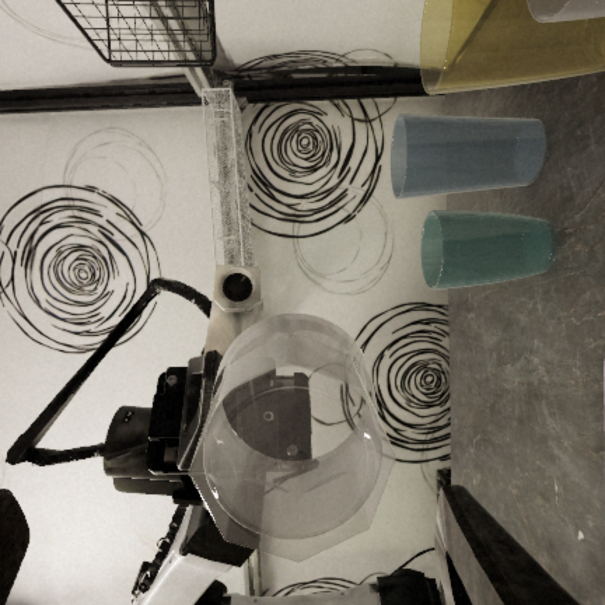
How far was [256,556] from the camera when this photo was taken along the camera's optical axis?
2.622 ft

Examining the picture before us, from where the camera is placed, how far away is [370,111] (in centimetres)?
78.3

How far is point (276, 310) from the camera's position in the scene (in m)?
0.809

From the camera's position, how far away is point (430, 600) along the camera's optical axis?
48.7 centimetres

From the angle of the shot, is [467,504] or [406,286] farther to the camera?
[406,286]

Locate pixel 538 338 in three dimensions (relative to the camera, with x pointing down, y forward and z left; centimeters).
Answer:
(3.8, 43.1, -25.0)

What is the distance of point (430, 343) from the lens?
800 millimetres

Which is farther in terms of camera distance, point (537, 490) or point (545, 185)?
point (537, 490)

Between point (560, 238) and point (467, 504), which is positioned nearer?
point (467, 504)

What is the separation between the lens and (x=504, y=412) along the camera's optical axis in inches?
20.24

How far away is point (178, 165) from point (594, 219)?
686 mm

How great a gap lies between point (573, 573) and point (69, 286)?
87.8 centimetres

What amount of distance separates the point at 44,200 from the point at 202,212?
29.7 cm

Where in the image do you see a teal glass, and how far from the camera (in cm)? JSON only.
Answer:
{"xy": [517, 240], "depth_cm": 38.7}

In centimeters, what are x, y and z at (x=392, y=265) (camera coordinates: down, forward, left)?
(-7.0, 79.7, -17.5)

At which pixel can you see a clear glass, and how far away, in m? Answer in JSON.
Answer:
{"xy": [287, 482], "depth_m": 0.135}

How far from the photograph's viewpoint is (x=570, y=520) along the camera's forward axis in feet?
1.250

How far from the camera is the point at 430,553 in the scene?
2.710ft

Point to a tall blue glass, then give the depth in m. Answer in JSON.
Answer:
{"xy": [446, 143], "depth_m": 0.401}

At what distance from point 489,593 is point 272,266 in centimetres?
75.9
